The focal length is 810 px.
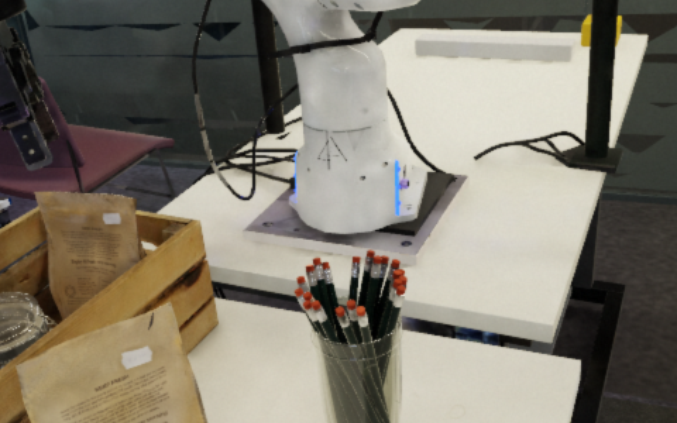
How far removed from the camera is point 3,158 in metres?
2.087

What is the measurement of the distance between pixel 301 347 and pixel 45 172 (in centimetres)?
157.1

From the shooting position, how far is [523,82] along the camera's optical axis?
1.622 m

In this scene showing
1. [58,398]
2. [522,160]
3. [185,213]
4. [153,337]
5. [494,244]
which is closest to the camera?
[58,398]

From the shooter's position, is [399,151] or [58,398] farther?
[399,151]

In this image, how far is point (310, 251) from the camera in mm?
1062

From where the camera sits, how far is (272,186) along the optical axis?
1254mm

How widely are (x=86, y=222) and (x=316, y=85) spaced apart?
32.5 cm

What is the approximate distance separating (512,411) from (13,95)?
1.743ft

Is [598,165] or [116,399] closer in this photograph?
[116,399]

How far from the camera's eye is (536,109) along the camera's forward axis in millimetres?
1482

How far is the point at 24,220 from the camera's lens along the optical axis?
93.0cm

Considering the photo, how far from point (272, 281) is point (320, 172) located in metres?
0.153

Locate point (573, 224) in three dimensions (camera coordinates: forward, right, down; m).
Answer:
(1.083, 0.310, 0.018)

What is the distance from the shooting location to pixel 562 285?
95.3 cm

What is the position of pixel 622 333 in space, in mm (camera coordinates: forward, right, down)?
(2113, 730, 314)

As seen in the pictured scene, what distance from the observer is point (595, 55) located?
1.177 meters
